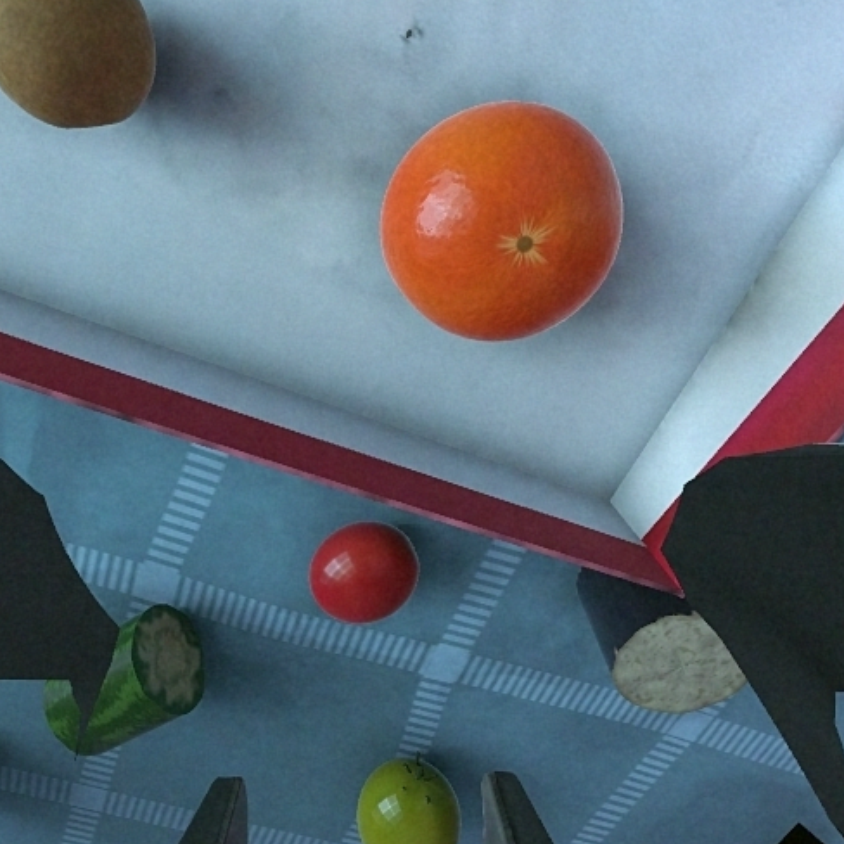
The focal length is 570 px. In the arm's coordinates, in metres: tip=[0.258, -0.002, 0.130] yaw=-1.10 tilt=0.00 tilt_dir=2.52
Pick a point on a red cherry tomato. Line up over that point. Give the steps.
Red cherry tomato: at (348, 566)
Going straight down, the gripper lands at: (363, 598)
Gap right in the picture ~ -0.004 m
Gap up in the picture ~ 0.007 m
Picture right, in the arm's axes = (cos(yaw), sin(yaw)) = (cos(-1.10), sin(-1.10)) = (0.454, -0.891)
Picture up, in the arm's axes = (-sin(yaw), cos(yaw)) = (0.891, 0.454)
Move = gap right * picture right + gap up * picture up = -0.004 * (0.454, -0.891) + 0.007 * (0.891, 0.454) = (0.004, 0.007) m
New position = tip + move = (0.258, -0.002) + (0.004, 0.007) = (0.262, 0.005) m
Length of the move = sqrt(0.004**2 + 0.007**2) = 0.008 m
Already lined up (within 0.02 m)? 0.008 < 0.02, so yes
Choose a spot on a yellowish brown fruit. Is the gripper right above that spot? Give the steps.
Yellowish brown fruit: at (66, 9)
Going straight down, the gripper lands at: (363, 598)
Gap right in the picture ~ -0.045 m
Gap up in the picture ~ 0.123 m
Picture right, in the arm's axes = (cos(yaw), sin(yaw)) = (cos(-1.10), sin(-1.10)) = (0.454, -0.891)
Picture up, in the arm's axes = (-sin(yaw), cos(yaw)) = (0.891, 0.454)
Move = gap right * picture right + gap up * picture up = -0.045 * (0.454, -0.891) + 0.123 * (0.891, 0.454) = (0.089, 0.096) m
New position = tip + move = (0.258, -0.002) + (0.089, 0.096) = (0.347, 0.094) m
Length of the move = sqrt(0.089**2 + 0.096**2) = 0.131 m
Lined up (within 0.02 m)? 0.131 >= 0.02, so no
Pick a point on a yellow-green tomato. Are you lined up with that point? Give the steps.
Yellow-green tomato: at (410, 820)
Going straight down, the gripper lands at: (363, 598)
Gap right in the picture ~ 0.013 m
Gap up in the picture ~ -0.084 m
Picture right, in the arm's axes = (cos(yaw), sin(yaw)) = (cos(-1.10), sin(-1.10)) = (0.454, -0.891)
Picture up, in the arm's axes = (-sin(yaw), cos(yaw)) = (0.891, 0.454)
Move = gap right * picture right + gap up * picture up = 0.013 * (0.454, -0.891) + (-0.084) * (0.891, 0.454) = (-0.069, -0.050) m
New position = tip + move = (0.258, -0.002) + (-0.069, -0.050) = (0.189, -0.052) m
Length of the move = sqrt((-0.069)**2 + (-0.050)**2) = 0.085 m
Lined up (within 0.02 m)? 0.085 >= 0.02, so no
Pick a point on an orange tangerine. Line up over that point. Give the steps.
Orange tangerine: at (514, 225)
Going straight down, the gripper lands at: (363, 598)
Gap right in the picture ~ 0.024 m
Gap up in the picture ~ 0.091 m
Picture right, in the arm's axes = (cos(yaw), sin(yaw)) = (cos(-1.10), sin(-1.10)) = (0.454, -0.891)
Picture up, in the arm's axes = (-sin(yaw), cos(yaw)) = (0.891, 0.454)
Move = gap right * picture right + gap up * picture up = 0.024 * (0.454, -0.891) + 0.091 * (0.891, 0.454) = (0.092, 0.020) m
New position = tip + move = (0.258, -0.002) + (0.092, 0.020) = (0.350, 0.018) m
Length of the move = sqrt(0.092**2 + 0.020**2) = 0.094 m
Already lined up (within 0.02 m)? 0.094 >= 0.02, so no
